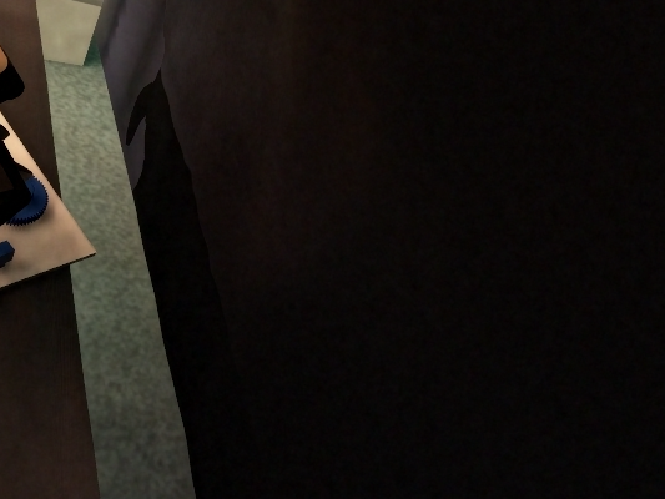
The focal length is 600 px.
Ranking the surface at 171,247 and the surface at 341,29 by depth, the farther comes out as the surface at 171,247.
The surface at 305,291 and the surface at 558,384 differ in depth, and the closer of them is the surface at 558,384.
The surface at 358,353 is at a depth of 884mm.
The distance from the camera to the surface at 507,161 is 576mm.
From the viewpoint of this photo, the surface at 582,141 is 502mm away.
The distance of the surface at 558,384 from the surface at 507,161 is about 212mm.
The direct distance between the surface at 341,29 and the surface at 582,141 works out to 447mm.
